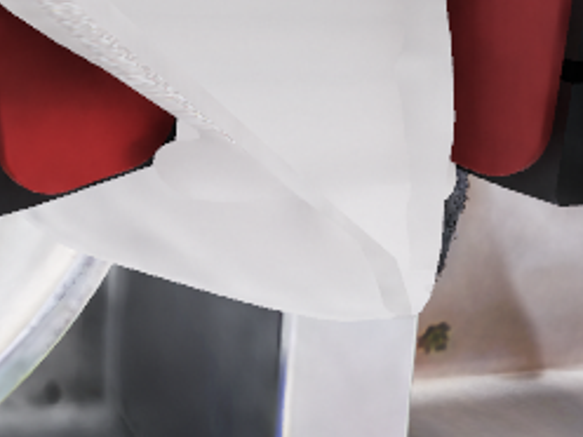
Seen from the camera, the point at (12, 196) lies at a depth of 118 mm.
The range from the camera to the point at (259, 99) is 102 mm.
From the look of it, the point at (283, 250) is 132 mm from the camera.
The distance from the camera to the point at (90, 71) is 117 mm.
The segment joining the point at (252, 212) and the point at (12, 196) has a length of 35 mm.
The point at (252, 212) sits 133 mm from the camera.
